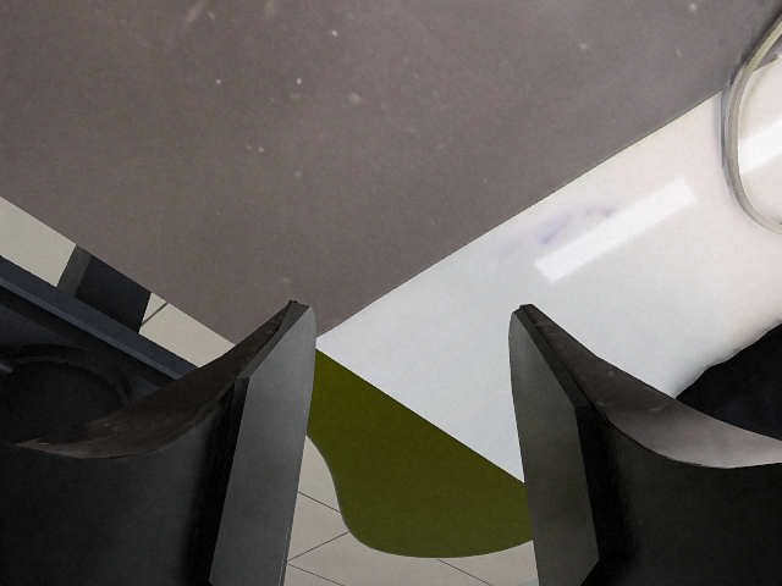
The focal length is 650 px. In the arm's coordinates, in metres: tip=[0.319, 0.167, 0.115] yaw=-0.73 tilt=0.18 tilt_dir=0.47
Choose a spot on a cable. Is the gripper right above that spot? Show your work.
Cable: at (733, 117)
Going straight down, the gripper lands at: (386, 41)
Gap right in the picture ≈ 0.138 m
Gap up in the picture ≈ -0.035 m
Picture right, in the arm's axes = (cos(yaw), sin(yaw)) = (cos(-0.73), sin(-0.73)) = (0.745, -0.667)
Picture up, in the arm's axes = (-sin(yaw), cos(yaw)) = (0.667, 0.745)
Move = gap right × picture right + gap up × picture up = 0.138 × (0.745, -0.667) + (-0.035) × (0.667, 0.745) = (0.079, -0.118) m
Goal = tip + move = (0.319, 0.167) + (0.079, -0.118) = (0.398, 0.049) m
Distance to move = √(0.079² + (-0.118)²) = 0.142 m
Lined up (within 0.02 m)? 0.142 ≥ 0.02, so no
